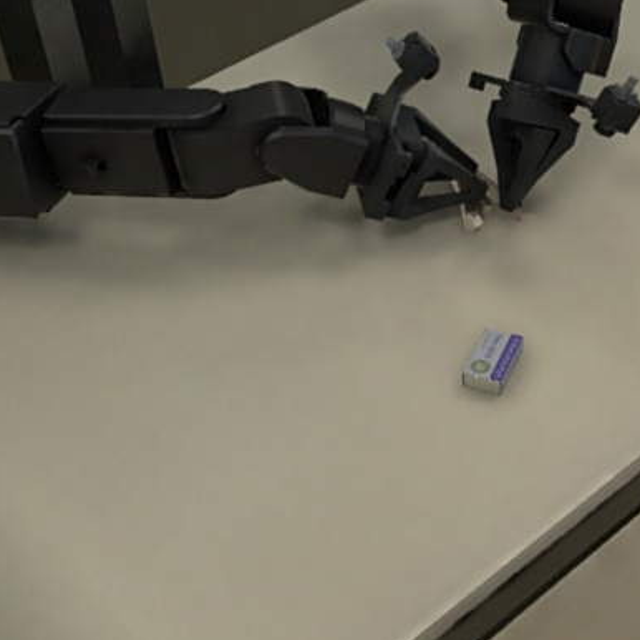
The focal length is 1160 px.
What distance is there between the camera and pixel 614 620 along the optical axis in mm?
639

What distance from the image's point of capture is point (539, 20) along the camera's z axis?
2.950 feet

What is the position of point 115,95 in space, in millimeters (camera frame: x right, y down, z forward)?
(-164, -180, 926)

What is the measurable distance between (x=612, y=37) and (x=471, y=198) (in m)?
0.17

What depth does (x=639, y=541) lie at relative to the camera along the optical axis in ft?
2.16

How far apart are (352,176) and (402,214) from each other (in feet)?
0.19

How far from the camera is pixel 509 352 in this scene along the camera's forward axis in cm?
83.6

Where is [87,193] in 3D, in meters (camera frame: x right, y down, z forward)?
(-0.194, -0.106, 0.964)

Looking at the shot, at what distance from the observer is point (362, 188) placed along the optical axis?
953mm

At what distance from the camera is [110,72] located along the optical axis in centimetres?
126.7

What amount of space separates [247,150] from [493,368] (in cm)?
25.4

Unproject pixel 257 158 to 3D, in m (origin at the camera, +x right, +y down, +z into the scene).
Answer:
(-0.049, -0.126, 0.904)

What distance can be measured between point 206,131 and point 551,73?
0.891 ft

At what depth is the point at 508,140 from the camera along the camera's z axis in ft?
3.16

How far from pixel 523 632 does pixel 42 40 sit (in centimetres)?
78.4

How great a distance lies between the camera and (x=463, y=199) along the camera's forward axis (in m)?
0.96

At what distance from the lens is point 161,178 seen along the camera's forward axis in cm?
92.1
